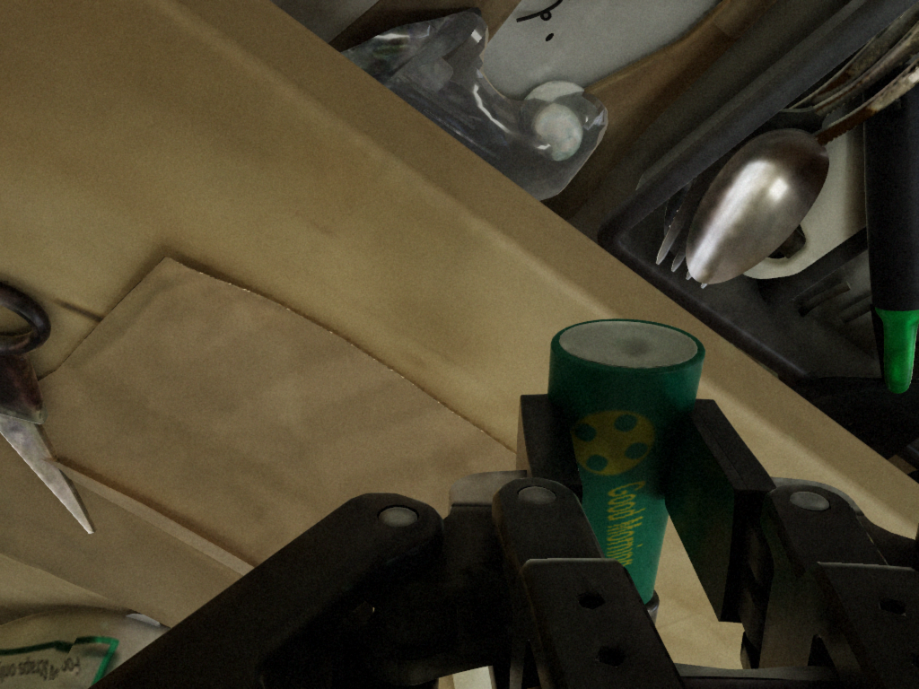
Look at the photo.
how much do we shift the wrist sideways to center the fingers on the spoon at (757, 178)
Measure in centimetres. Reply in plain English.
The arm's lateral step to align the jaws with the spoon at (757, 178) is 10.6 cm right.

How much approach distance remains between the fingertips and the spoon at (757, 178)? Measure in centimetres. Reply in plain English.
Moving straight along its axis, the tool tip reaches the level of the spoon at (757, 178) after 26.5 cm.

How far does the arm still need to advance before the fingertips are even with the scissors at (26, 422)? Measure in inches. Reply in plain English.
Along the gripper's pointing direction, the scissors at (26, 422) lies ahead of the fingertips by 5.2 in.

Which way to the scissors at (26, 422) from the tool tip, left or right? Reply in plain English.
Relative to the gripper, the scissors at (26, 422) is on the left.

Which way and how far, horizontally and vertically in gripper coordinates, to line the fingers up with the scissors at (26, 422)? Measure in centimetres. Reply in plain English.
The alignment correction needed for the scissors at (26, 422) in the gripper frame is 16.9 cm left and 5.3 cm down.

